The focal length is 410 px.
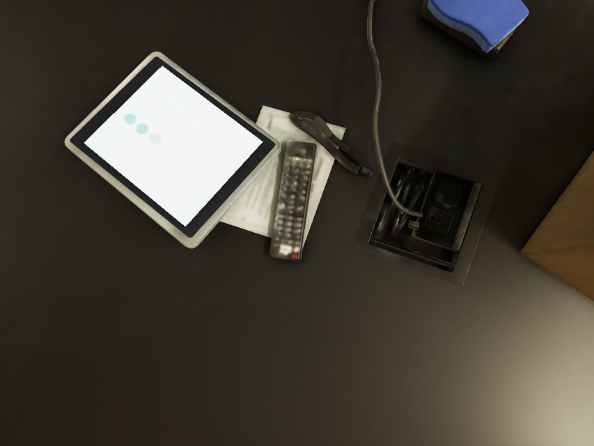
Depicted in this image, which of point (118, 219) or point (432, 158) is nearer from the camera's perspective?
point (432, 158)

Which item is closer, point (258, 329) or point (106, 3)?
point (258, 329)

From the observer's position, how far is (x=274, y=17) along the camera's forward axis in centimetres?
65.6

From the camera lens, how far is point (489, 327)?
1.872ft

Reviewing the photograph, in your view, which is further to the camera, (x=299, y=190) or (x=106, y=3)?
(x=106, y=3)

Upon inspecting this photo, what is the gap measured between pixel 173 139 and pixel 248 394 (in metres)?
0.386

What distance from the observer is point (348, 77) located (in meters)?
0.631

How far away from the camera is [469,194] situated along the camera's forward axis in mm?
595

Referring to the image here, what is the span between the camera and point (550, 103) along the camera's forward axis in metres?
0.590

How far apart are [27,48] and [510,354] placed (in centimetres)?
91.3

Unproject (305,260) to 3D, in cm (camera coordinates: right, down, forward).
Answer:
(1.2, 5.5, 61.1)

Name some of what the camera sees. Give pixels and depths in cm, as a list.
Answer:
- cable [368, 24]: 59.6 cm
- remote control [295, 221]: 59.8 cm
- tablet [176, 168]: 57.8 cm

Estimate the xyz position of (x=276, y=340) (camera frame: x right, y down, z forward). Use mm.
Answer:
(-30, 172, 605)

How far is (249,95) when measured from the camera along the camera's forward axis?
64.8 centimetres

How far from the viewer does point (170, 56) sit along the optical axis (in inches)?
26.48

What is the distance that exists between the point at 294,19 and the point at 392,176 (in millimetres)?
292

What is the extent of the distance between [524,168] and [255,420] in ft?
1.708

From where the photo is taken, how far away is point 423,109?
0.611 m
